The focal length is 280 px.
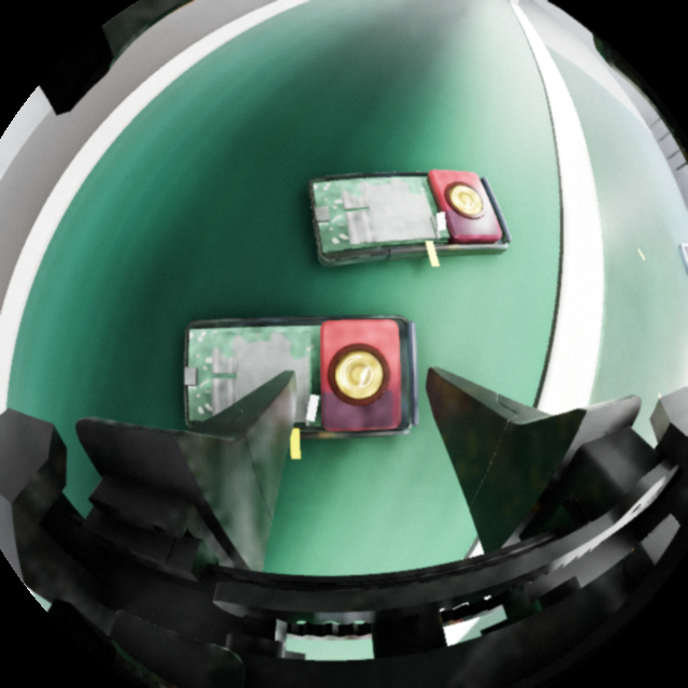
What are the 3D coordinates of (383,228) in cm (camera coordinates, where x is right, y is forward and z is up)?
(2.0, 13.0, 5.8)

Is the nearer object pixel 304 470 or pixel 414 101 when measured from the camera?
pixel 304 470

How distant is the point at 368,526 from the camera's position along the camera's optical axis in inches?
4.85

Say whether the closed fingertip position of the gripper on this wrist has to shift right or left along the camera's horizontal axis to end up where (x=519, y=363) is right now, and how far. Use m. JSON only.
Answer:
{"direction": "right", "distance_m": 0.094}

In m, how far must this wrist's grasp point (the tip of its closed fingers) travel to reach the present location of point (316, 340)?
0.029

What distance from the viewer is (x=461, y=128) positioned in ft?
0.519

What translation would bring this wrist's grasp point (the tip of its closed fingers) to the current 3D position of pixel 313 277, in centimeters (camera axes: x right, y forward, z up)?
(-2.3, 2.7, 4.9)

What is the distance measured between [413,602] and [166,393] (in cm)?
14.9

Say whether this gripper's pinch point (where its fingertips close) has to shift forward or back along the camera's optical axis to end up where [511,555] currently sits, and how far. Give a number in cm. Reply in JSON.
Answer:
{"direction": "back", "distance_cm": 7.5}

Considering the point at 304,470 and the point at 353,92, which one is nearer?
the point at 304,470

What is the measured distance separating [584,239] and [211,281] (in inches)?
10.40

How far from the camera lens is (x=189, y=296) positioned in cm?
13.4

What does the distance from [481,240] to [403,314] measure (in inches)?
2.39

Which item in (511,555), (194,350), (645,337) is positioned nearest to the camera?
(511,555)

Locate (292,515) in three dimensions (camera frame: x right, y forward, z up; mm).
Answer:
(-26, 123, -89)

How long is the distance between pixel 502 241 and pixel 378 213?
7.6cm

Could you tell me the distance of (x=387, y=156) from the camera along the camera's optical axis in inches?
5.90

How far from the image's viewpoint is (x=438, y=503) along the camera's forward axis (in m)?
0.126

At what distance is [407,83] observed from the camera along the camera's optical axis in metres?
0.164

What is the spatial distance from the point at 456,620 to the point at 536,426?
0.046m

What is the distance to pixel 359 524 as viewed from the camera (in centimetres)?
12.3

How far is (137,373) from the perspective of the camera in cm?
12.8

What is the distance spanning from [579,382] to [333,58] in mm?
349

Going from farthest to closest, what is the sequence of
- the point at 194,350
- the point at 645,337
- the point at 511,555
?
the point at 645,337 > the point at 194,350 > the point at 511,555

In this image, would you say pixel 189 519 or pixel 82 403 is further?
pixel 82 403

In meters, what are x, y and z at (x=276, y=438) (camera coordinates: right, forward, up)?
(-0.020, 0.079, -0.029)

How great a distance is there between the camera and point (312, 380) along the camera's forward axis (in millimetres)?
121
